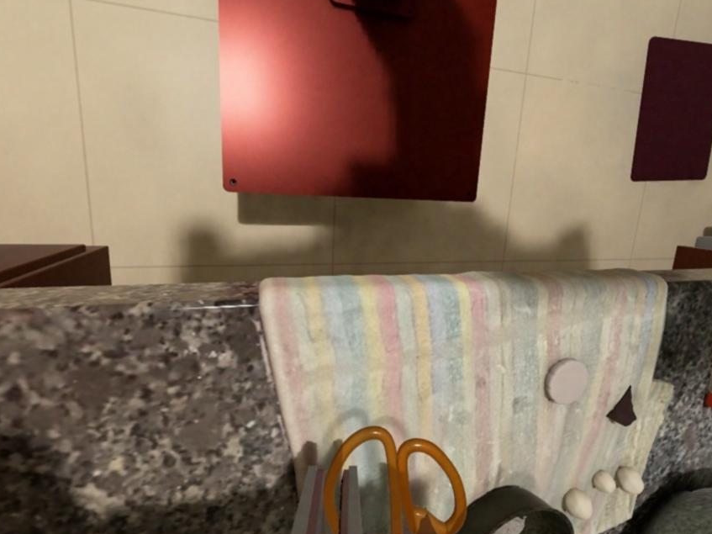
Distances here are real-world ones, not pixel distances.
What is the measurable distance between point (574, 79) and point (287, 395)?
1.374 metres

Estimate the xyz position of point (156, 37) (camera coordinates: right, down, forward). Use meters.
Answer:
(-0.464, -0.535, 0.768)

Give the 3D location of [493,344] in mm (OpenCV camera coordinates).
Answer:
(81, 45, 204)

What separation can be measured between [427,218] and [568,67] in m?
0.680

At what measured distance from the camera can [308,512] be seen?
0.394 ft

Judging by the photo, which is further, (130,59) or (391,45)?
(130,59)

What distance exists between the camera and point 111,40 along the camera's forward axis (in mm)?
746

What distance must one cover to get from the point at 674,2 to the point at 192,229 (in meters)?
1.746

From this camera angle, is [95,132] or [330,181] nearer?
[330,181]

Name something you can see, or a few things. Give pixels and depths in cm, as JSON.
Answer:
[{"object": "orange handled scissors", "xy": [438, 530], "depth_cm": 14.0}, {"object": "pale round disc", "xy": [566, 381], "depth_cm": 22.0}]

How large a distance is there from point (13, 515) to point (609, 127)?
1.579 m

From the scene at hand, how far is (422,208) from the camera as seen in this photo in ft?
3.442

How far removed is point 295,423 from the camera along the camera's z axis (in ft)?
0.588

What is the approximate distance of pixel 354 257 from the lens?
1.022m

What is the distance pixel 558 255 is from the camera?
123.9 cm

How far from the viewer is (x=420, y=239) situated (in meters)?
1.070

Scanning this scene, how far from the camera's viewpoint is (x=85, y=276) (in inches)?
28.44

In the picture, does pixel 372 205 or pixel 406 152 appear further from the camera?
pixel 372 205
